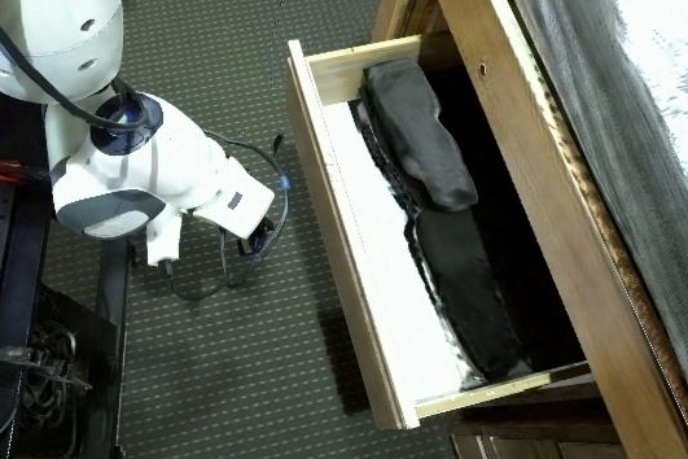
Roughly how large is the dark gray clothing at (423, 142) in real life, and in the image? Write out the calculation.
True size: about 29.5 cm
Endpoints: (388, 59), (453, 211)
Apparent size = sqrt((453 - 388)^2 + (211 - 59)^2) = 165 px
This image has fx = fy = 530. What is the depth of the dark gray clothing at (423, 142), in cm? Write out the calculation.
Depth = focal length * true size / apparent size = 530 * 29.5 / 165 = 94.8 cm
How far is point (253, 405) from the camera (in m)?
1.358
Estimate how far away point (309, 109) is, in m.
0.819
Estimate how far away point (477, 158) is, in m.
0.899
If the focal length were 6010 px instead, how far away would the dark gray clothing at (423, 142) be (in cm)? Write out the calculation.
Depth = focal length * true size / apparent size = 6010 * 29.5 / 165 = 1074.5 cm
